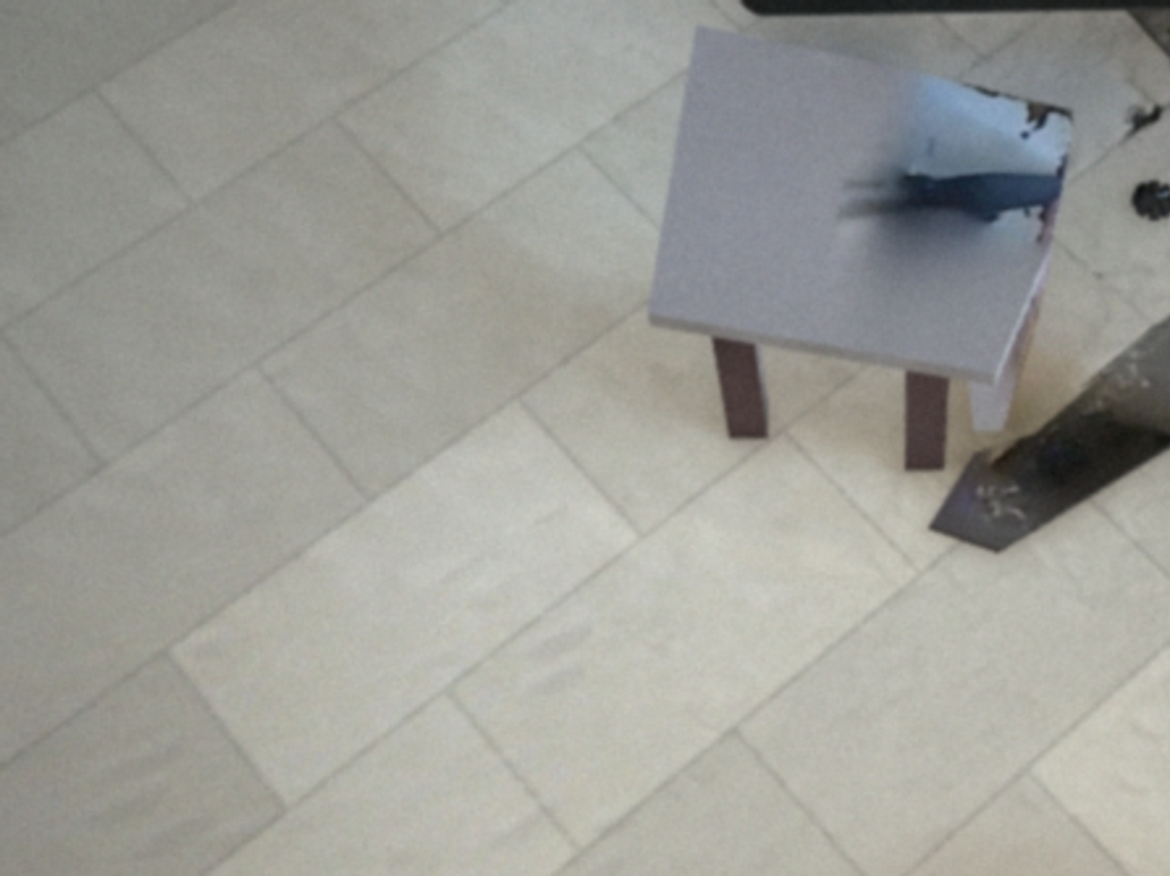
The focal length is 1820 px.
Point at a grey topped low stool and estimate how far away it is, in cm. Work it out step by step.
Pixel: (785, 148)
Endpoints: (664, 221), (1043, 295)
Apparent size = √((1043 − 664)² + (295 − 221)²) = 386 px
Physical size ≈ 24.1 cm
Distance = focal length × physical size ÷ apparent size = 1820 × 24.1 ÷ 386 = 113.6 cm
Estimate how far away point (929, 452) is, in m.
1.273
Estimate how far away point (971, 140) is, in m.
1.164
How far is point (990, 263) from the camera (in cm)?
112.1
